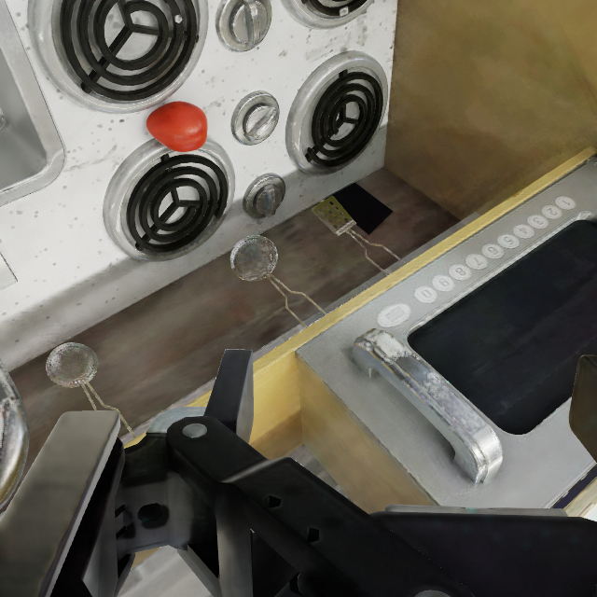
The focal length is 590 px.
closest between the hanging utensil at column 260, row 263 and the hob knob at column 243, row 26: hob knob
closer to camera (the red toy tomato at column 175, row 132 vs point column 154, row 371): red toy tomato at column 175, row 132
point column 311, row 104 distance to camera (cm): 59.0
point column 204, row 186 distance from viewpoint (cm): 56.9
estimated 3D distance, the hob knob at column 243, row 26 to point column 356, row 475 (cm): 36.1
point column 546, row 416 camera range (cm): 35.2
the red toy tomato at column 175, row 132 to the hanging utensil at column 260, row 263 straight line (cm): 14.8
